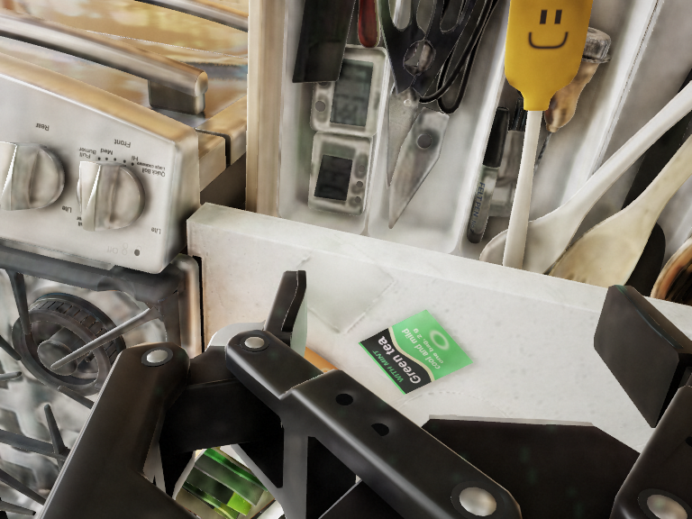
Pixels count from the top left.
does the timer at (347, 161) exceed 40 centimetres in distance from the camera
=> yep
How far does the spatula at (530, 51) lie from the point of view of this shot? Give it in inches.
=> 16.9 inches
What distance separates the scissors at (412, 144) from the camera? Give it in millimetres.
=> 495 millimetres
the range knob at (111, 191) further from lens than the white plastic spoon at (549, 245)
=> nope
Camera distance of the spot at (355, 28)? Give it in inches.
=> 19.5 inches
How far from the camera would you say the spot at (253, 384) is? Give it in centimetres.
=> 10.5 centimetres
